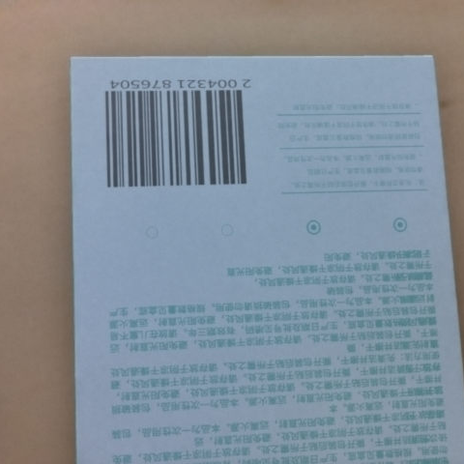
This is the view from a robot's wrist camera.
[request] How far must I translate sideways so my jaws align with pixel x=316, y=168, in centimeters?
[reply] right: 1.1 cm
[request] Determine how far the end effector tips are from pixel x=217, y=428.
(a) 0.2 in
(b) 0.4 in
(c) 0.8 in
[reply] (c) 0.8 in
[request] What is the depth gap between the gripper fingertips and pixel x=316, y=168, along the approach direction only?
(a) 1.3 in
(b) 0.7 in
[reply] (a) 1.3 in
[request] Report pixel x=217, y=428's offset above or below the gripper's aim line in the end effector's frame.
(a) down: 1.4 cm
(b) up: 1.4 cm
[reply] (a) down: 1.4 cm
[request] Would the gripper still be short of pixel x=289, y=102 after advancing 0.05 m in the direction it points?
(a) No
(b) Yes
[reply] (a) No
